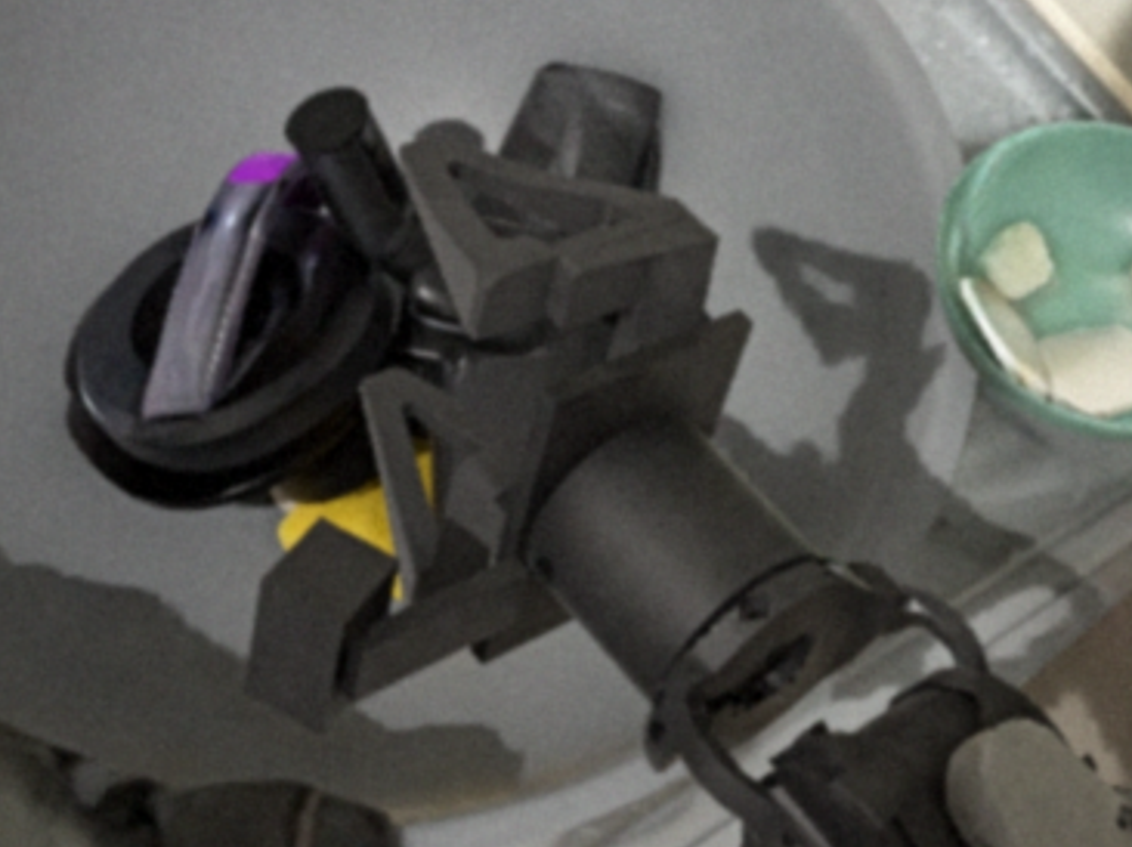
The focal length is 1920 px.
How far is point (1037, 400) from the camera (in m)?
0.70
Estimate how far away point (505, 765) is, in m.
0.76
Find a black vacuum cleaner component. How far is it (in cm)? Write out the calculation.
Position in the image: (273, 298)
Endpoints: (122, 491), (370, 260)
Size in the image = √((370 − 122)² + (491 − 260)²) = 339 px
Real size ≈ 14.3 cm
Depth = focal length × real size ÷ size in the image = 1920 × 14.3 ÷ 339 = 81.0 cm
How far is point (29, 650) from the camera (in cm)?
77.5
